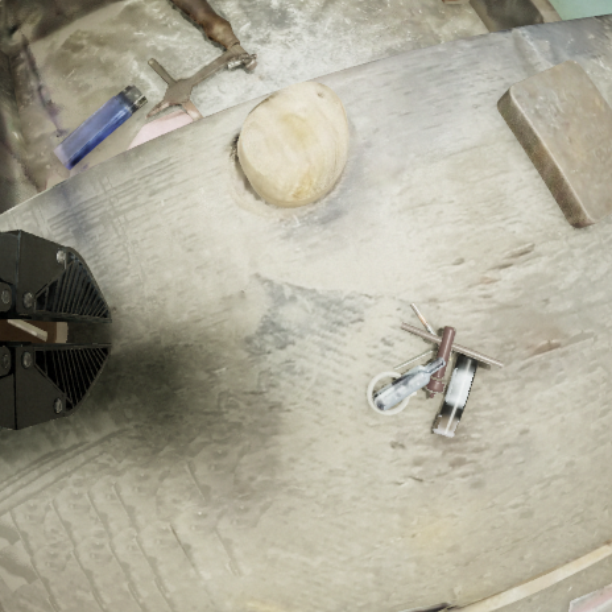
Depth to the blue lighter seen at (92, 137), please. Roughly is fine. 35 cm
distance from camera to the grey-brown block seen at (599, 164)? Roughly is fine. 23 cm
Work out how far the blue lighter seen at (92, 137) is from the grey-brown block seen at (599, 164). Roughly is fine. 36 cm
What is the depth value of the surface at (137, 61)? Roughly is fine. 37 cm
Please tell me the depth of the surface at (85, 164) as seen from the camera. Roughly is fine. 36 cm
